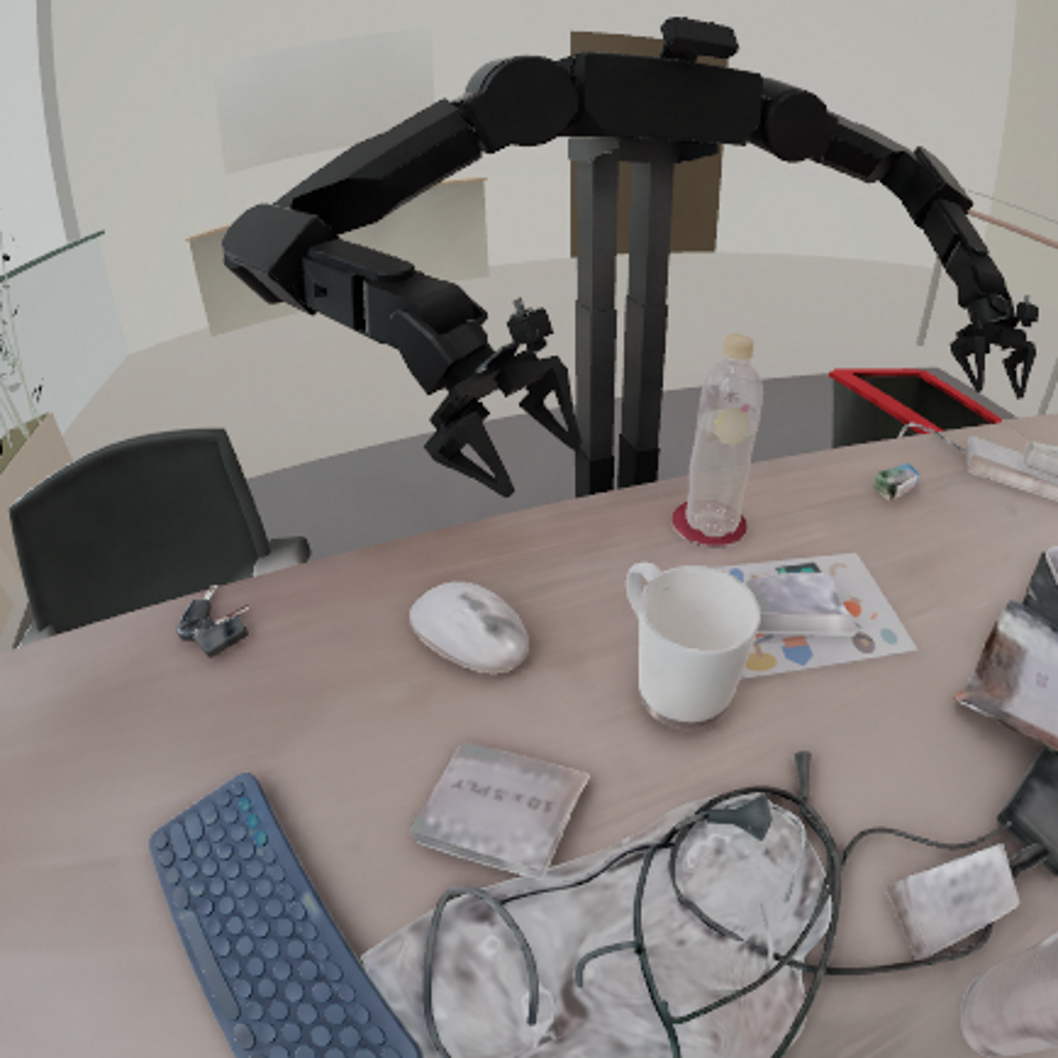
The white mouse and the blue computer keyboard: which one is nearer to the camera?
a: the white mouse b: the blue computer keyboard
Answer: b
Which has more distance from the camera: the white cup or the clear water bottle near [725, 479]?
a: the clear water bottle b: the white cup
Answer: a
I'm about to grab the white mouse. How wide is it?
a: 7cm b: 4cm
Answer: a
